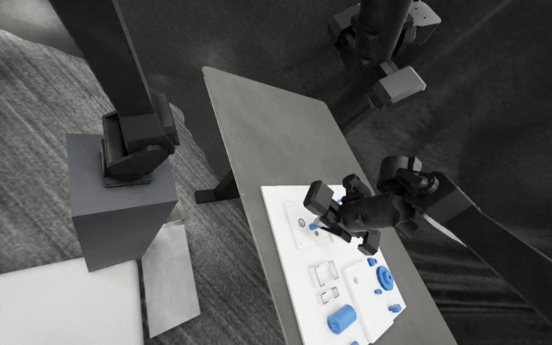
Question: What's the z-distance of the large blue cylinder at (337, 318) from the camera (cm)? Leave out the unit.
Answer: 40.4

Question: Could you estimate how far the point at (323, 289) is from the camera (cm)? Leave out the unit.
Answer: 45.6

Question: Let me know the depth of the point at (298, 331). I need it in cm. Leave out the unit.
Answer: 38.5

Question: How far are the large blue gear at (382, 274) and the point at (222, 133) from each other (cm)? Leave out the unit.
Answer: 58.0

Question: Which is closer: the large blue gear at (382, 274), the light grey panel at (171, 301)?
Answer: large blue gear

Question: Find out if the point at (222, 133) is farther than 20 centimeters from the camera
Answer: Yes

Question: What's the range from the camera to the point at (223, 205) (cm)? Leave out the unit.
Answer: 125.6

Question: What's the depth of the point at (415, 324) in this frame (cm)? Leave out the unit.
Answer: 58.5

